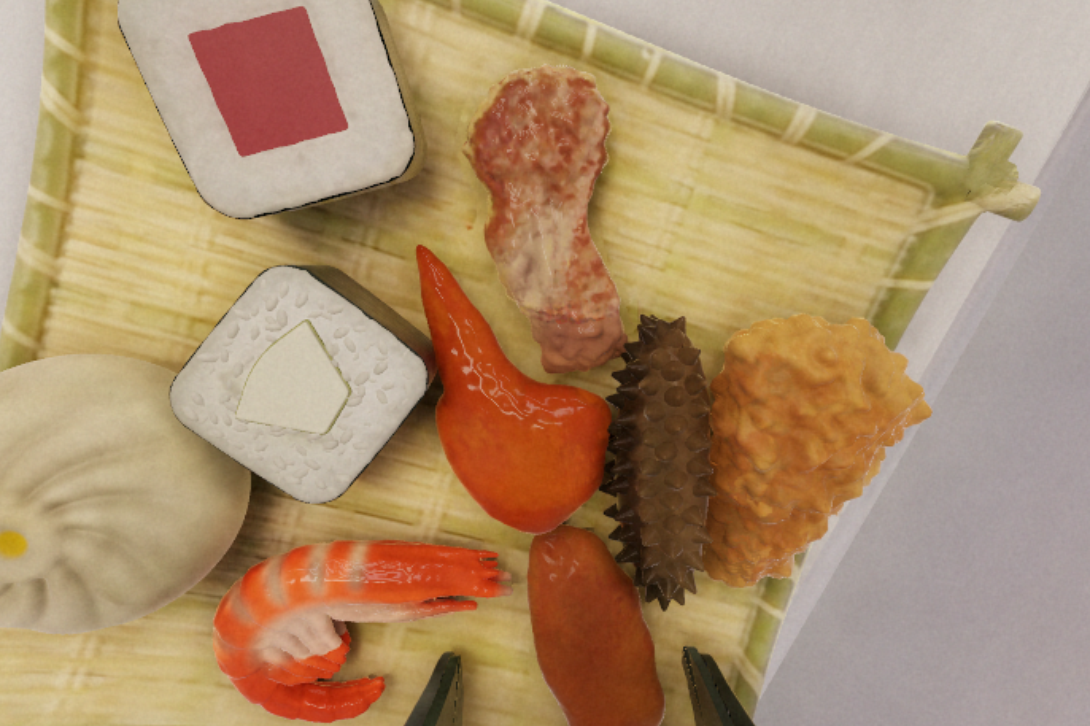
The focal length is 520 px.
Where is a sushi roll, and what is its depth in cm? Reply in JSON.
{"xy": [272, 54], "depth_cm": 9.2}
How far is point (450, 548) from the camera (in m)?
0.13
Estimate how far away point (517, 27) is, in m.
0.12
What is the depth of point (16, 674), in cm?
12.1
